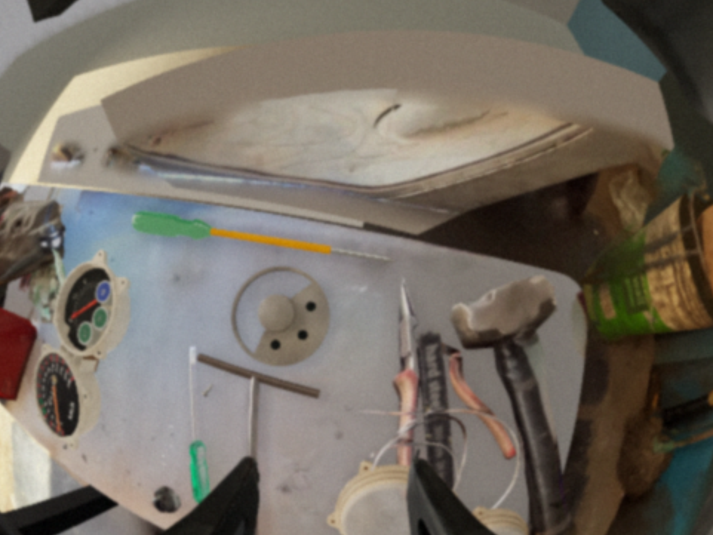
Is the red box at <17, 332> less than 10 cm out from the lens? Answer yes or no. No.
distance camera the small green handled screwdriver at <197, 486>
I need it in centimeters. The small green handled screwdriver at <197, 486> sits about 19.9 cm away.
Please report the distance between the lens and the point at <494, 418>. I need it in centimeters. The point at <494, 418> sits about 22.4 cm away.
